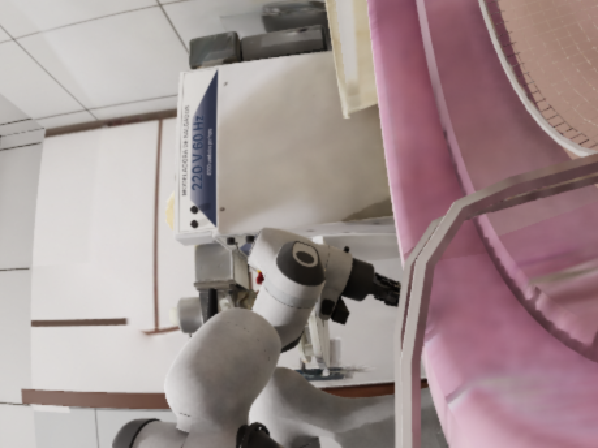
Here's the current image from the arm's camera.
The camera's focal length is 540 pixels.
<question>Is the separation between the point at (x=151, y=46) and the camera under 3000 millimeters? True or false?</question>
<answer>True</answer>
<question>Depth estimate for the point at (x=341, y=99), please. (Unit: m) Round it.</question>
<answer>0.96 meters</answer>
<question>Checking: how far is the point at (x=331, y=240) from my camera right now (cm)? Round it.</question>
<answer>117 centimeters</answer>
